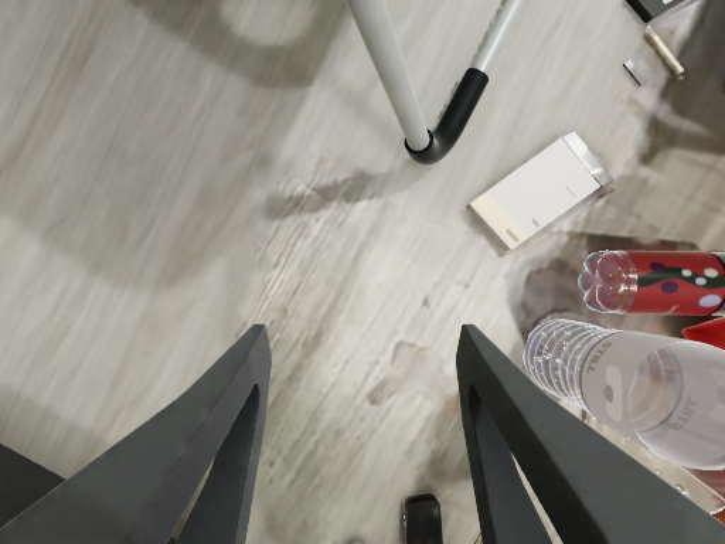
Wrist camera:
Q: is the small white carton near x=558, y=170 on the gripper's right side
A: Yes
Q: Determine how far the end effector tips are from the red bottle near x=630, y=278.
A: About 288mm
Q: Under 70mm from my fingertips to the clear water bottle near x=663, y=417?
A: No
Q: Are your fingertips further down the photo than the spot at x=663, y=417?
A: No
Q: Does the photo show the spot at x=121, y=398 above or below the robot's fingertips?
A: Below
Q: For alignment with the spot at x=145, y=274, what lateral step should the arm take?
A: 187mm left
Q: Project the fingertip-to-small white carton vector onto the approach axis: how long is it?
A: About 253mm
